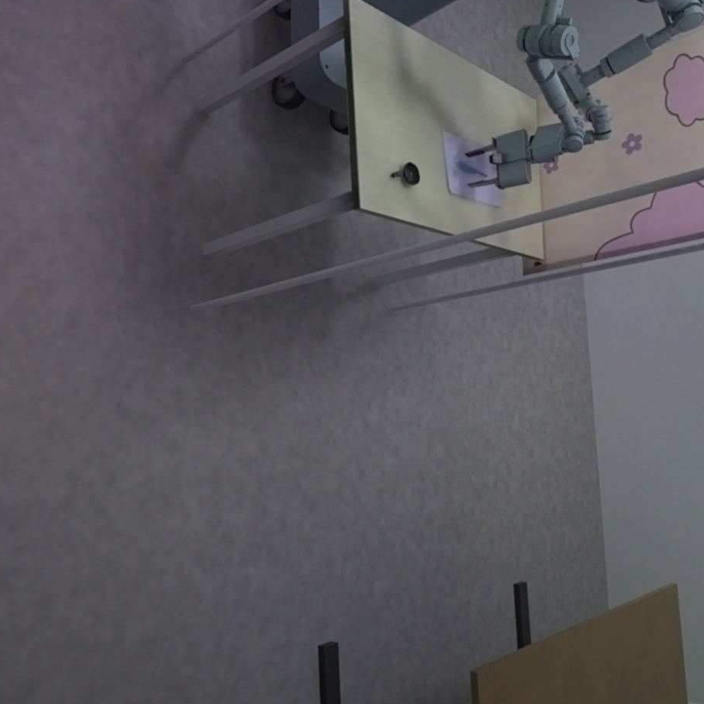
What's the distance from my viewpoint to pixel 370,61?
[A] 2.07 m [B] 4.39 m
Answer: A
What's the distance to pixel 312,556 from the camera position?
[A] 2.69 m [B] 0.64 m [C] 5.54 m [D] 1.31 m
Answer: A
What is the distance between the camera and pixel 537,199?
[A] 1.64 m [B] 7.05 m [C] 2.67 m [D] 4.34 m
Answer: C
If I'm looking through this camera, how far away is pixel 119,160?
[A] 1.57 m [B] 2.31 m [C] 4.98 m [D] 3.39 m
Answer: B
Pixel 259,309 — depth?
[A] 5.31 m [B] 2.65 m
Answer: B
